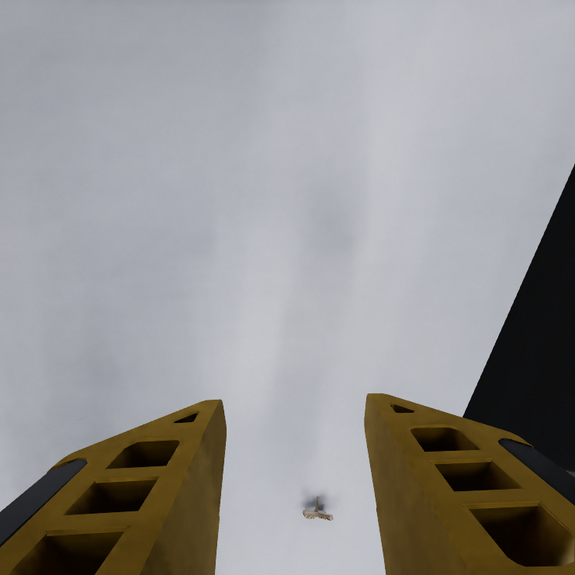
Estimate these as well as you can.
Describe the move, relative to the hand, that would put the fingertips at the spot at <316, 197>. A rough figure will do. -> 0.01 m to the right, 0.05 m up, 0.07 m forward.
Tell the distance of the fingers tips to the spot at <253, 57>. A rough figure will do. -> 0.12 m.
